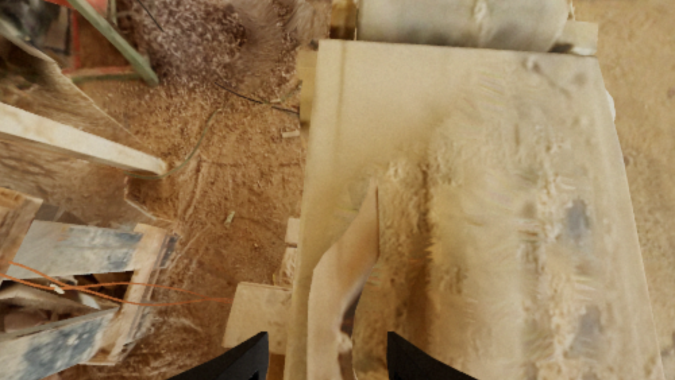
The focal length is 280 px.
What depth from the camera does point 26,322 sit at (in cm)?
97.5

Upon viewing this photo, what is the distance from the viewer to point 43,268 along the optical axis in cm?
59.5

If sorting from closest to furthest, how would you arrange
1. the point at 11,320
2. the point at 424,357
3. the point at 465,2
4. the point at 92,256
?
the point at 424,357 < the point at 465,2 < the point at 92,256 < the point at 11,320

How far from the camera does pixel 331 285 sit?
0.148m

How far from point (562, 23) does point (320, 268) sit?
0.854 ft

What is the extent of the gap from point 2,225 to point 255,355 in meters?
0.585

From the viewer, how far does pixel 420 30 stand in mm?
225

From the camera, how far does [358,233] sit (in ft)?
0.506

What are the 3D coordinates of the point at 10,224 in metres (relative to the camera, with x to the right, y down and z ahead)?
(-0.520, 0.055, 0.443)

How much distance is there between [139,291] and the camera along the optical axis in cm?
87.6

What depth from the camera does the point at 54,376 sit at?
95.0 cm

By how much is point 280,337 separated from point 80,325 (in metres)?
0.717

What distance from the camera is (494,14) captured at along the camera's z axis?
217 mm

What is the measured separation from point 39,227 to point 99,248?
0.576 feet

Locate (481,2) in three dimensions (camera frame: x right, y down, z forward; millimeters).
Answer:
(110, -144, 215)

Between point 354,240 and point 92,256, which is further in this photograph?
point 92,256

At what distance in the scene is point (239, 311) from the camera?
1.171ft

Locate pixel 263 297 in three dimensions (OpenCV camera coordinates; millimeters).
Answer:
(-95, 139, 361)

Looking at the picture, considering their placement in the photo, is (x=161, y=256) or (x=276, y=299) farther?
(x=161, y=256)

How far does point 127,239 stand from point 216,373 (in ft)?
3.099

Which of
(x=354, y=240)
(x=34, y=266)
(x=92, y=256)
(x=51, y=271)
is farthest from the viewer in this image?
(x=92, y=256)

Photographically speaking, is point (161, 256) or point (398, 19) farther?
point (161, 256)

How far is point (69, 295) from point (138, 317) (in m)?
0.214
